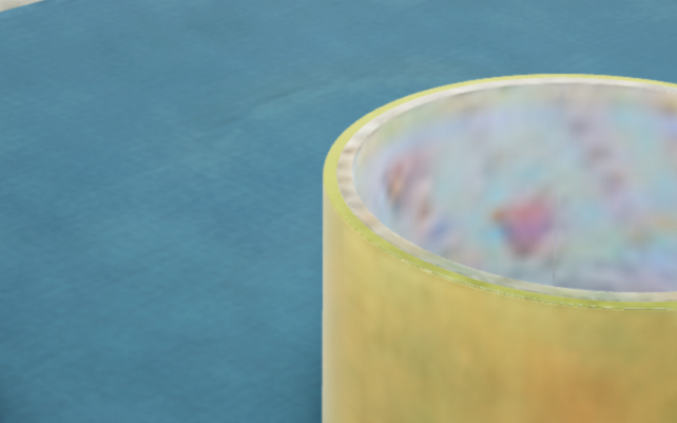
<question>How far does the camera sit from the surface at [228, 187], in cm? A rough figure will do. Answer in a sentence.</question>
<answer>The camera is separated from the surface at [228, 187] by 39 cm.</answer>
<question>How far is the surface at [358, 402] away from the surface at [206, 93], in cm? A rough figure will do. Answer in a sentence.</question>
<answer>The distance of the surface at [358, 402] from the surface at [206, 93] is about 19 cm.</answer>
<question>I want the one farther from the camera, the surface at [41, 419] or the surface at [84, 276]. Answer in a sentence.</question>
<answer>Given the surface at [41, 419] and the surface at [84, 276], the farther one from the lens is the surface at [84, 276].</answer>
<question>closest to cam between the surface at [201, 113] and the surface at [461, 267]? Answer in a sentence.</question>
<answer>The surface at [201, 113] and the surface at [461, 267] differ in depth, and the closer of them is the surface at [461, 267].</answer>
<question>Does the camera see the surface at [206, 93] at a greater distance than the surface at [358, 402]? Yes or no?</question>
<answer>yes</answer>
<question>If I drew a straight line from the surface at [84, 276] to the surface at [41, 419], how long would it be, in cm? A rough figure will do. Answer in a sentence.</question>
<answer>The segment joining the surface at [84, 276] and the surface at [41, 419] has a length of 5 cm.</answer>
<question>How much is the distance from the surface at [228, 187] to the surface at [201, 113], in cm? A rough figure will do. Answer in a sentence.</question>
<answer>As the crow flies, the surface at [228, 187] to the surface at [201, 113] is 4 cm.</answer>
